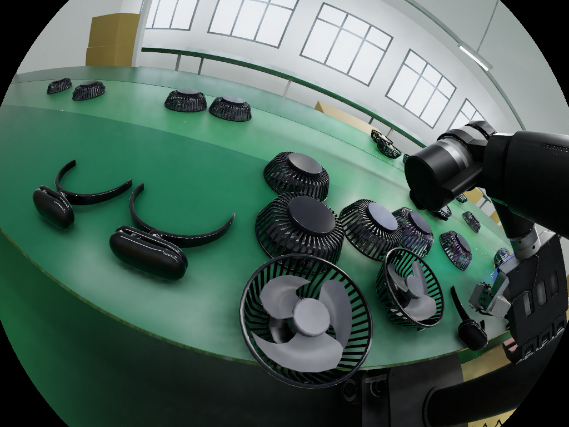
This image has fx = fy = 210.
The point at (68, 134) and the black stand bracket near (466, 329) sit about 97 centimetres from each other.
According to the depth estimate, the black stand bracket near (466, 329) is 25 centimetres from the camera.
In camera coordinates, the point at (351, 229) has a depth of 38 centimetres.
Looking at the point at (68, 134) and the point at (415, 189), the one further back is the point at (68, 134).
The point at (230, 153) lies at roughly 43 centimetres from the camera.
